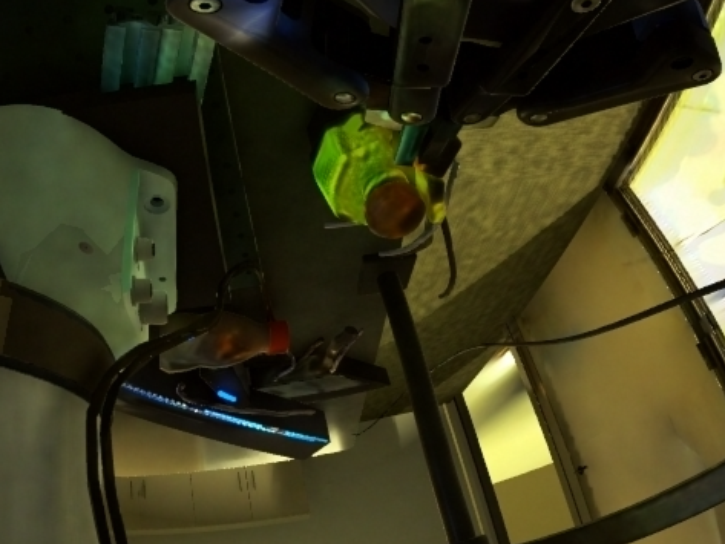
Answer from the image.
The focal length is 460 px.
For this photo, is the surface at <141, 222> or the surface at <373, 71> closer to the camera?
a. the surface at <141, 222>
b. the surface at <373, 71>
b
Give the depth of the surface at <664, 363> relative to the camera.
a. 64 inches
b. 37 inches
a
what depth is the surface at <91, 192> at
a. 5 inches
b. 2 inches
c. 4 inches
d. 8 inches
d
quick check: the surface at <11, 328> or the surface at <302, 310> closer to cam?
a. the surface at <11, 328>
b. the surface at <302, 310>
a
